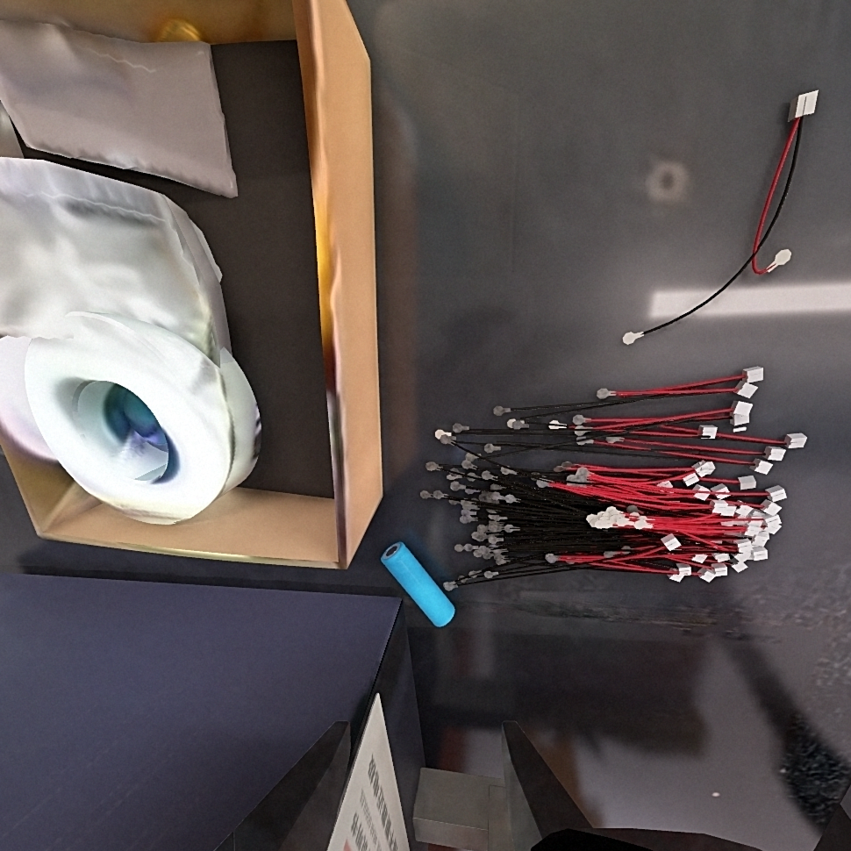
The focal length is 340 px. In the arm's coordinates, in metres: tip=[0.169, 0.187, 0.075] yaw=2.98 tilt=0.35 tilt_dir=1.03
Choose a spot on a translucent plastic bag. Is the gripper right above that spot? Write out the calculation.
Translucent plastic bag: at (171, 273)
Going straight down, the gripper lands at: (458, 551)
Error right in the picture ≈ -0.089 m
Error up in the picture ≈ 0.126 m
Picture right, in the arm's axes = (cos(yaw), sin(yaw)) = (cos(2.98), sin(2.98)) = (-0.987, 0.161)
Picture up, in the arm's axes = (-sin(yaw), cos(yaw)) = (-0.161, -0.987)
Move = error right × picture right + error up × picture up = -0.089 × (-0.987, 0.161) + 0.126 × (-0.161, -0.987) = (0.068, -0.139) m
New position = tip + move = (0.169, 0.187) + (0.068, -0.139) = (0.237, 0.048) m
Distance to move = √(0.068² + (-0.139)²) = 0.155 m
Lined up (within 0.02 m)? 0.155 ≥ 0.02, so no
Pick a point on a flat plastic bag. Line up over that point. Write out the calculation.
Flat plastic bag: at (59, 84)
Going straight down, the gripper lands at: (458, 551)
Error right in the picture ≈ -0.115 m
Error up in the picture ≈ 0.176 m
Picture right, in the arm's axes = (cos(yaw), sin(yaw)) = (cos(2.98), sin(2.98)) = (-0.987, 0.161)
Picture up, in the arm's axes = (-sin(yaw), cos(yaw)) = (-0.161, -0.987)
Move = error right × picture right + error up × picture up = -0.115 × (-0.987, 0.161) + 0.176 × (-0.161, -0.987) = (0.085, -0.192) m
New position = tip + move = (0.169, 0.187) + (0.085, -0.192) = (0.254, -0.005) m
Distance to move = √(0.085² + (-0.192)²) = 0.210 m
Lined up to begin with (within 0.02 m)? 0.210 ≥ 0.02, so no
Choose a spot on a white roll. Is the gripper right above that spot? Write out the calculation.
White roll: at (113, 417)
Going straight down, the gripper lands at: (458, 551)
Error right in the picture ≈ -0.132 m
Error up in the picture ≈ 0.077 m
Picture right, in the arm's axes = (cos(yaw), sin(yaw)) = (cos(2.98), sin(2.98)) = (-0.987, 0.161)
Picture up, in the arm's axes = (-sin(yaw), cos(yaw)) = (-0.161, -0.987)
Move = error right × picture right + error up × picture up = -0.132 × (-0.987, 0.161) + 0.077 × (-0.161, -0.987) = (0.118, -0.097) m
New position = tip + move = (0.169, 0.187) + (0.118, -0.097) = (0.287, 0.090) m
Distance to move = √(0.118² + (-0.097)²) = 0.153 m
Lined up (within 0.02 m)? 0.153 ≥ 0.02, so no
